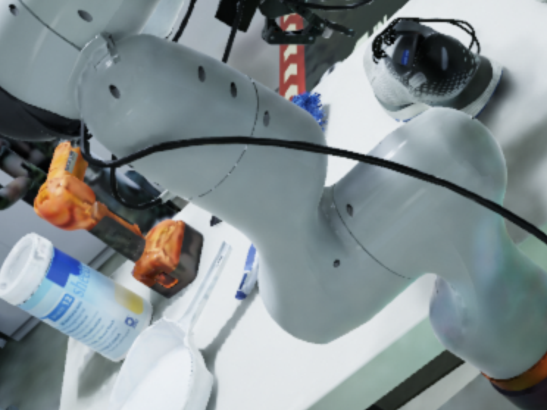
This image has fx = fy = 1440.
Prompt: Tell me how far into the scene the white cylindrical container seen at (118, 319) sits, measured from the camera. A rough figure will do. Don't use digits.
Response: Two hundred eleven centimetres

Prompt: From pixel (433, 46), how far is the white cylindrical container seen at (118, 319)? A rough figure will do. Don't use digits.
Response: Sixty-eight centimetres

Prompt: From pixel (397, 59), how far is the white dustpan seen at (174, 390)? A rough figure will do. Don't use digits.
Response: Fifty-four centimetres

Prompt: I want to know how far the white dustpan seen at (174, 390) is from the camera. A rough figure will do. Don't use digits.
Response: One hundred ninety-six centimetres

